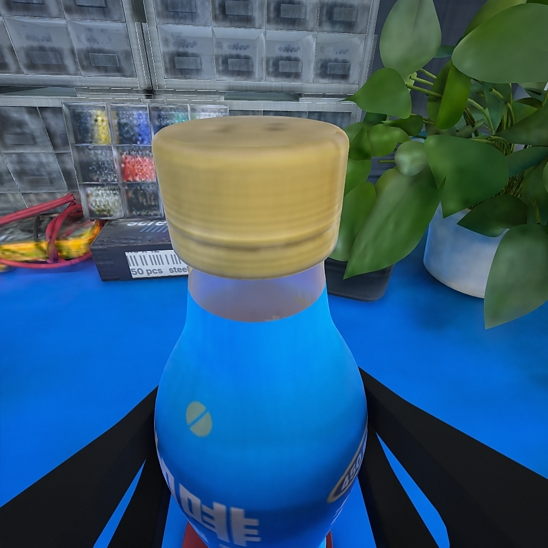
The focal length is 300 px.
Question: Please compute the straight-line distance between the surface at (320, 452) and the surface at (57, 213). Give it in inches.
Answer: ~19.6 inches.

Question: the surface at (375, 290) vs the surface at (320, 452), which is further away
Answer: The surface at (375, 290).

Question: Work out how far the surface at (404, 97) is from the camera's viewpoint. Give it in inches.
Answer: ~9.2 inches.

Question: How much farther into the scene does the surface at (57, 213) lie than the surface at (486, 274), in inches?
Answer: ~3.1 inches.

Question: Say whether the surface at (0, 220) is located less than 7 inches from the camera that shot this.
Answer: No.

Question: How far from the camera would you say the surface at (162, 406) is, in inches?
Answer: ~2.7 inches.

